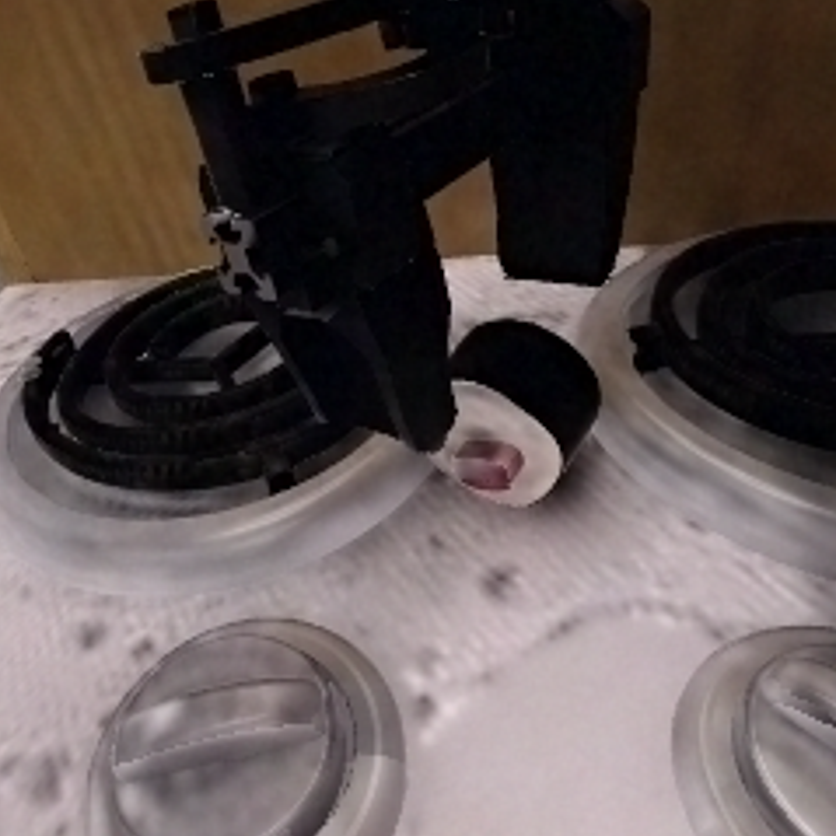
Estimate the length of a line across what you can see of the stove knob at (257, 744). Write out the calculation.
Real size ≈ 3.5 cm
Edges: (119, 814), (335, 706)
Apparent size = sqrt((335 - 119)^2 + (814 - 706)^2) = 241 px
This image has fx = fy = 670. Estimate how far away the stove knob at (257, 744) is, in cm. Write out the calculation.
Distance from the camera = focal length * real size / apparent size = 670 * 3.5 / 241 = 9.7 cm
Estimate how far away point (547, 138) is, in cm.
12.5
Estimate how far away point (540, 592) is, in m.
0.132
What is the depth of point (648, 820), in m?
0.100
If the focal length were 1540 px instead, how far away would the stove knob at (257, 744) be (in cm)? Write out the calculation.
Distance from the camera = focal length * real size / apparent size = 1540 * 3.5 / 241 = 22.4 cm
